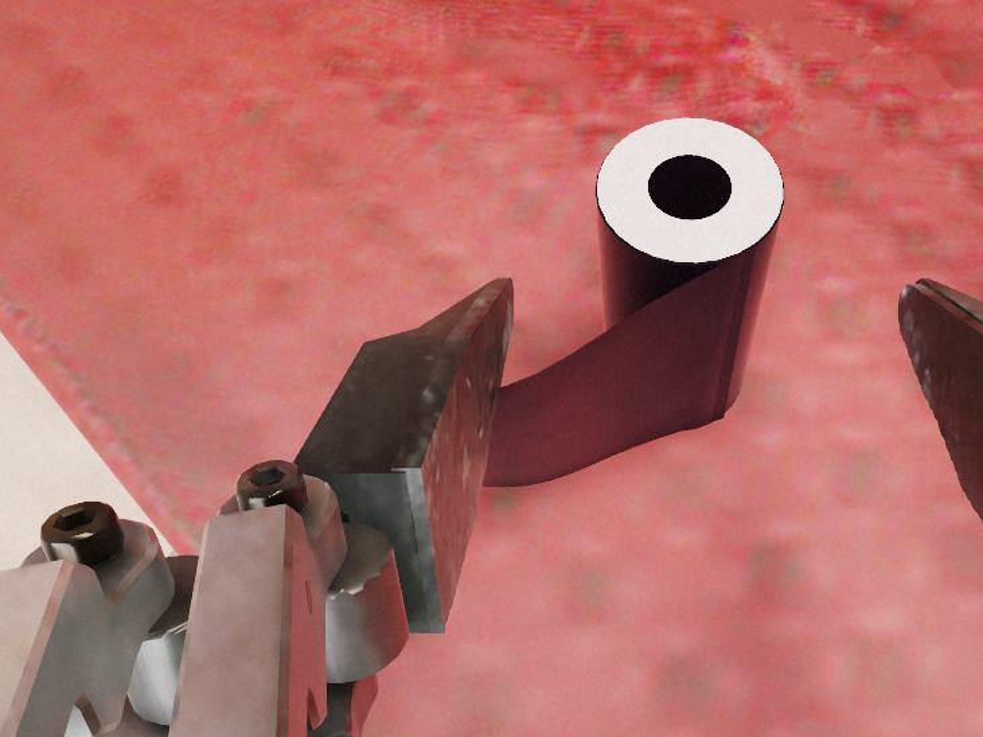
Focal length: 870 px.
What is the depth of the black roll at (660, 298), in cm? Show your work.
Actual size ≈ 7.0 cm
Opposite edges: (580, 470), (740, 130)
Size in pixels = √((740 - 580)² + (470 - 130)²) = 376 px
Depth = focal length × actual size / size in pixels = 870 × 7.0 / 376 = 16.2 cm
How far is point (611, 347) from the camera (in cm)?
12.9
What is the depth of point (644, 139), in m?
0.138
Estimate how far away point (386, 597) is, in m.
0.074
